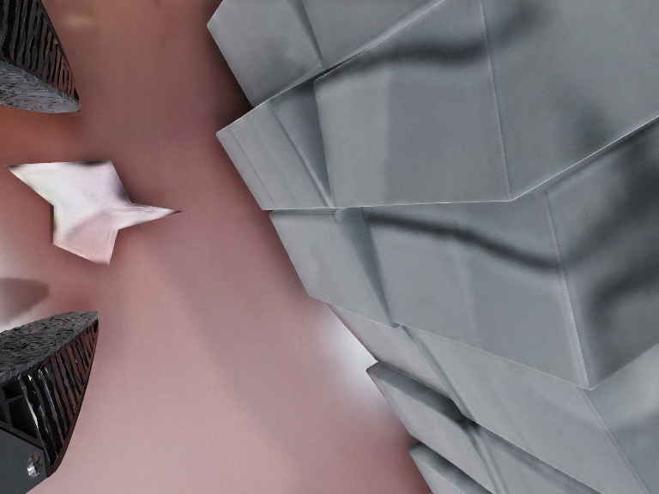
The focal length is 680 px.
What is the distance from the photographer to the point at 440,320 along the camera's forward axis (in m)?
0.145

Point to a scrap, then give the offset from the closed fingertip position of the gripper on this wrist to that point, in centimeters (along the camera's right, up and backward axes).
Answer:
(76, 226), offset (-0.7, -0.4, -1.4)

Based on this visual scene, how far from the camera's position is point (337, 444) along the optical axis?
9.70 inches

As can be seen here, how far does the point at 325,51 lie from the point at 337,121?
1.9cm

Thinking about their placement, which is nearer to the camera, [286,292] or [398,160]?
[398,160]

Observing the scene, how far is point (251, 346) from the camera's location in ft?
0.769

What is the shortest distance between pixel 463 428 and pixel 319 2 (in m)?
0.116

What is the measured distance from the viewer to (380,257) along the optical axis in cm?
16.6

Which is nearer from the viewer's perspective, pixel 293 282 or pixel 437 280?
pixel 437 280

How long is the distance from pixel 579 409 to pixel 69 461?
16.6 centimetres

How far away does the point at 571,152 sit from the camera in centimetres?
9.6

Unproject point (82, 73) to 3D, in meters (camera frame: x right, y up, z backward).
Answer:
(-0.078, 0.055, -0.213)

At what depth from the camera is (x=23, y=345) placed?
0.513ft

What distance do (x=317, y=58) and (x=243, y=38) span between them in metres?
0.047

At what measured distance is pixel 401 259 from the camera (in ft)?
0.508

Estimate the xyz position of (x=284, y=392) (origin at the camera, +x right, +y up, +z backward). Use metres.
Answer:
(-0.016, -0.051, -0.239)

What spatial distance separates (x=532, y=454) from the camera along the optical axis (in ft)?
0.517

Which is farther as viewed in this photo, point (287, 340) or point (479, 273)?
point (287, 340)
